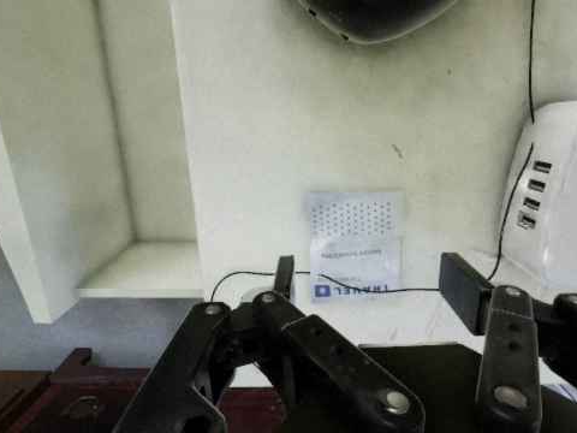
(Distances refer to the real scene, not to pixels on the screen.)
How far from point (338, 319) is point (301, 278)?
0.04 m

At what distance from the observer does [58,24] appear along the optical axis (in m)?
0.30

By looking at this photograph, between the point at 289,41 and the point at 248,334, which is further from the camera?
the point at 289,41

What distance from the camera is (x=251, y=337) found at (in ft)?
0.36

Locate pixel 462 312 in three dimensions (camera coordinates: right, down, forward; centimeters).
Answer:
(7.5, 4.1, 13.4)

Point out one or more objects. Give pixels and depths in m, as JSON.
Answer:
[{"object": "flat square packet", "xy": [369, 244], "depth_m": 0.203}]

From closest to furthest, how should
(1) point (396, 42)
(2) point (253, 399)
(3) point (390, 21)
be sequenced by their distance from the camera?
(3) point (390, 21), (1) point (396, 42), (2) point (253, 399)

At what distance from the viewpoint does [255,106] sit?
187 mm

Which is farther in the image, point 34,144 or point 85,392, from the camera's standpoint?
point 85,392

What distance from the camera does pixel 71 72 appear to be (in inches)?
12.27

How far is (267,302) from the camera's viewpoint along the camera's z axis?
112 millimetres

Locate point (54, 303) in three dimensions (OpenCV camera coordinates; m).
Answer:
(-0.199, 0.075, 0.293)

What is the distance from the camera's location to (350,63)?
177 millimetres

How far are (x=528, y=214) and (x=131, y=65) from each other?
0.39m

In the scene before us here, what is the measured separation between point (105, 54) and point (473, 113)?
0.37m

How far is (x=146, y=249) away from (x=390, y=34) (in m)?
0.35

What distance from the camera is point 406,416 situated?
62 mm

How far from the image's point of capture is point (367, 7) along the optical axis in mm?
132
